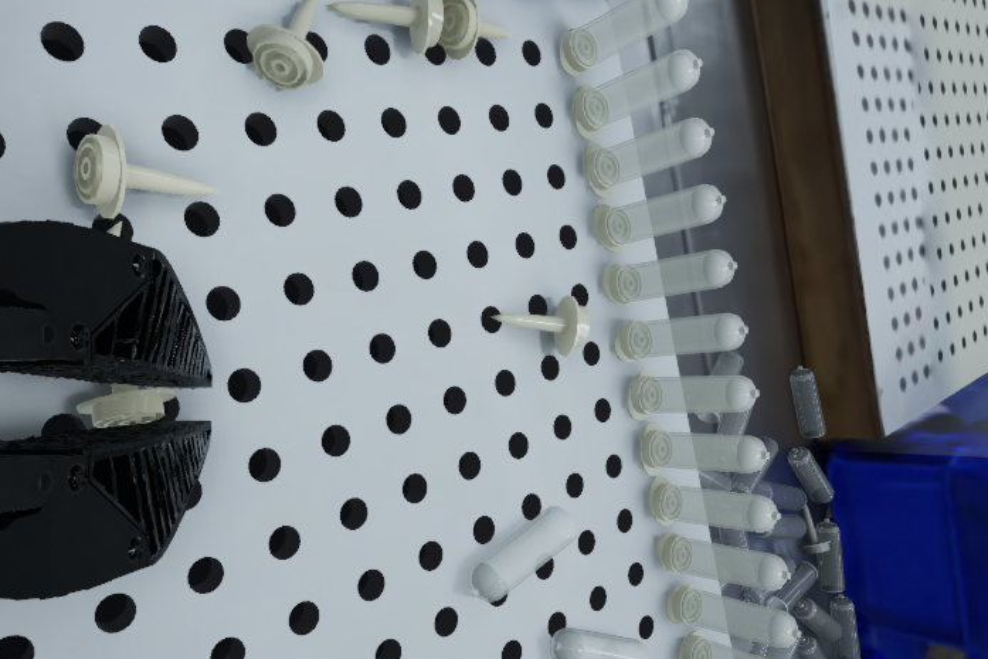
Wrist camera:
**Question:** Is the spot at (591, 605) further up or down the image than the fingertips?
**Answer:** Down.

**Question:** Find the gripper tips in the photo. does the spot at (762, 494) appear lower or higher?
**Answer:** Lower.

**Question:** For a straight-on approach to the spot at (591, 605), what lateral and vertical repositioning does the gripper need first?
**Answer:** 116 millimeters to the right and 85 millimeters down.

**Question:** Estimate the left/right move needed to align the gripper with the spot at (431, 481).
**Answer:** 57 millimeters to the right.

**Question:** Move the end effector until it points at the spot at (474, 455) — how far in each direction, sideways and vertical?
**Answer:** 71 millimeters to the right and 19 millimeters down.

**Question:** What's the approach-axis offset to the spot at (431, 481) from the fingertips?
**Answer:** Approximately 60 millimeters.

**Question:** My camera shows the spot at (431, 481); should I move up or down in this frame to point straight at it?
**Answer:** Down.

